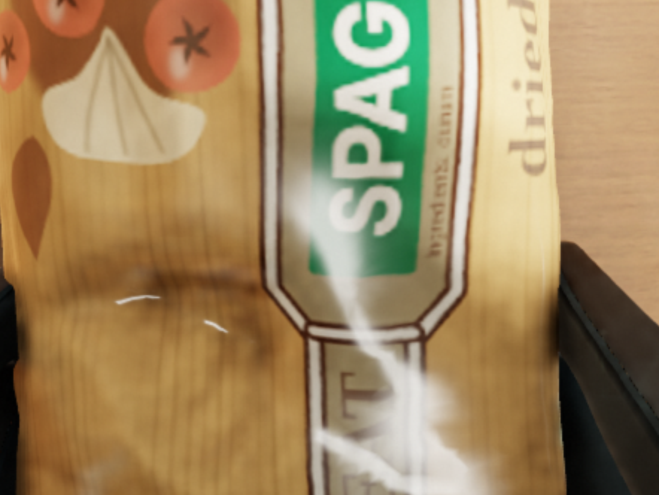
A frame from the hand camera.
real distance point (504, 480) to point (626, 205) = 79 millimeters
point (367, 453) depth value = 82 millimeters
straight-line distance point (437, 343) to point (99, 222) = 44 millimeters
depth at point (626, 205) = 137 millimeters
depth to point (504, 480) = 82 millimeters
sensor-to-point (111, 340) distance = 82 millimeters
